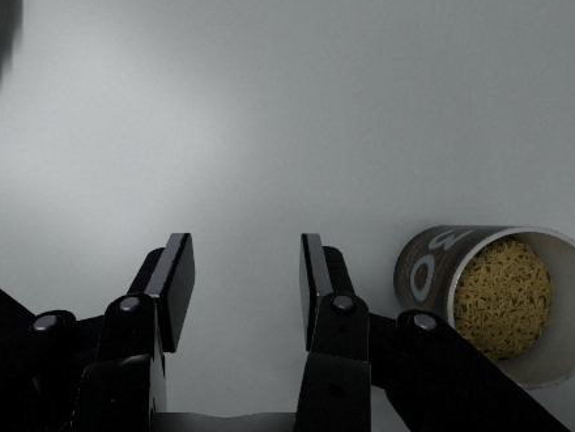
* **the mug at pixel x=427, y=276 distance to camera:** 23.2cm
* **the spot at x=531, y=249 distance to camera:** 24.4cm
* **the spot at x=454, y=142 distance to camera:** 29.6cm
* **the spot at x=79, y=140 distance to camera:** 27.8cm
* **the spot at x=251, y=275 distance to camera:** 28.6cm
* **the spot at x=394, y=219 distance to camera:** 29.3cm
